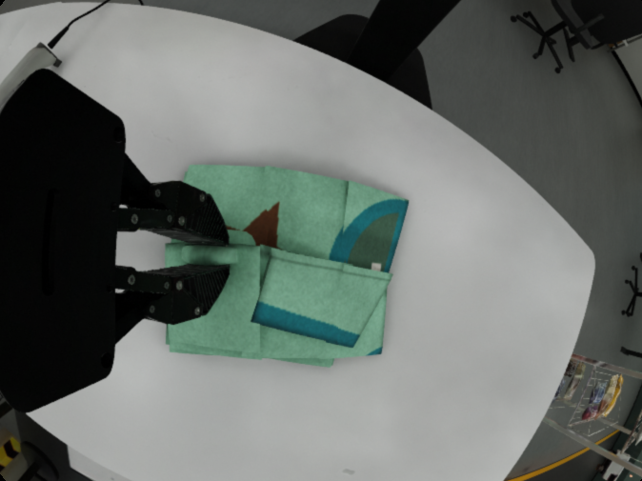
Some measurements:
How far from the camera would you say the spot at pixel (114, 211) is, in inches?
2.6 in

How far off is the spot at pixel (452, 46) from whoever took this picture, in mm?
1171 mm

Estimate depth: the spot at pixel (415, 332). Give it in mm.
279 mm

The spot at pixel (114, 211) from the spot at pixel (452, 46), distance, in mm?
1764 mm

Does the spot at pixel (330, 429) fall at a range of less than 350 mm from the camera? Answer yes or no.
Yes

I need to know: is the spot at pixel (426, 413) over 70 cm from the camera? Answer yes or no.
No

